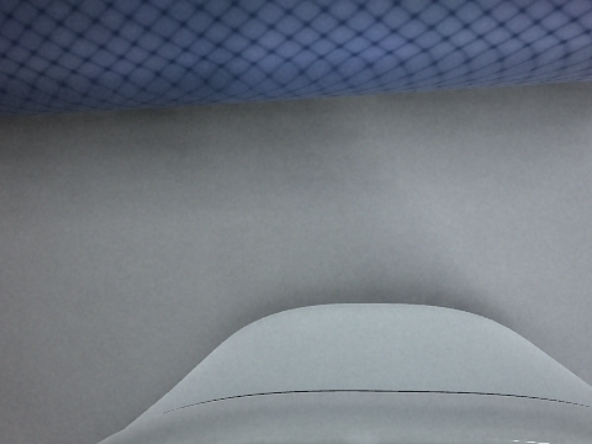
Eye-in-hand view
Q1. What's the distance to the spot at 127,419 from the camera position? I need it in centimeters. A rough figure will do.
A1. 24 centimeters

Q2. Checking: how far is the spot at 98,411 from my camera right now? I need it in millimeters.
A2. 237 millimeters

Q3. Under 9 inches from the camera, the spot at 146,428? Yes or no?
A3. yes

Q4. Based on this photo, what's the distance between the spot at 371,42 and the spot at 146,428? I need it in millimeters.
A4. 111 millimeters

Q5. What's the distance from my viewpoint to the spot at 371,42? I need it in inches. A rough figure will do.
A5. 7 inches

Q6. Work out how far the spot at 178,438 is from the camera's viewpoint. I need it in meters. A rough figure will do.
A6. 0.10 meters

